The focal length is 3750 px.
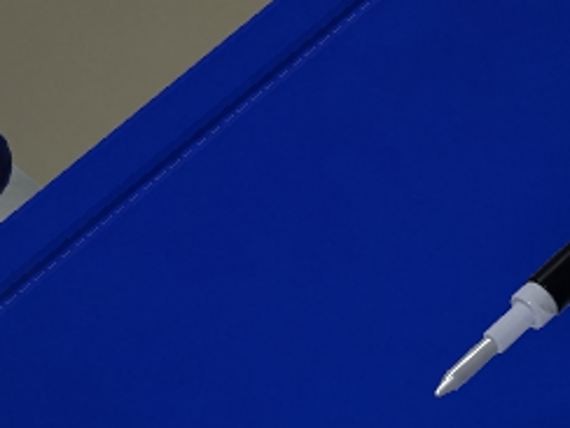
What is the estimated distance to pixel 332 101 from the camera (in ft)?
1.695

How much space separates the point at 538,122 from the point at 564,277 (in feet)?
0.181

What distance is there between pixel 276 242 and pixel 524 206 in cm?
3.4

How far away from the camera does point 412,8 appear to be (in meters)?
0.526

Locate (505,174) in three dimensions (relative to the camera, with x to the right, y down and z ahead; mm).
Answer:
(30, -5, 507)

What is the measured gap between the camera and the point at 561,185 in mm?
505

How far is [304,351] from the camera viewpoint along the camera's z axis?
1.614 feet

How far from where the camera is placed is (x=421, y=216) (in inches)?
19.84

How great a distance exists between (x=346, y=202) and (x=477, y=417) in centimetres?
3.9

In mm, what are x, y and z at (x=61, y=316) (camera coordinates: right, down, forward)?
(-30, 14, 498)

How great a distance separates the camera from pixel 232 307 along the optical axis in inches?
19.57

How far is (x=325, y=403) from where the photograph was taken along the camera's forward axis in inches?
19.17

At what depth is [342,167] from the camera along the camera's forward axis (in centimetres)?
51.0

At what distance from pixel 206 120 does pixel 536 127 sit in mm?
45

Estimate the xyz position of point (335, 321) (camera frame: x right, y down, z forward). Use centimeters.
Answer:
(0.7, 1.4, 49.5)

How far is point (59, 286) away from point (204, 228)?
0.021m

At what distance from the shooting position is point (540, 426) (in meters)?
0.483

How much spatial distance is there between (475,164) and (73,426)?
67 millimetres
